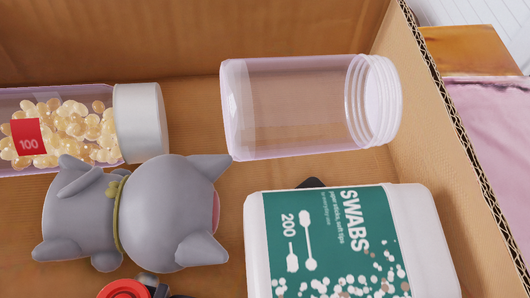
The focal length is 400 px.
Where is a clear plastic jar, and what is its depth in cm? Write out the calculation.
Position in the image: (312, 102)
Edge pixels: (222, 111), (402, 95)
Size in pixels = sqrt((402 - 222)**2 + (111 - 95)**2) = 181 px
True size ~ 9.2 cm
Distance = focal length * true size / size in pixels = 400 * 9.2 / 181 = 20.3 cm
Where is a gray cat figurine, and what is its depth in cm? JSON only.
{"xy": [112, 208], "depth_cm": 16.8}
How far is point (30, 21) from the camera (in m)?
0.197
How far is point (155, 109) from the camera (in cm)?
18.7
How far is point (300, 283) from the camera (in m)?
0.150
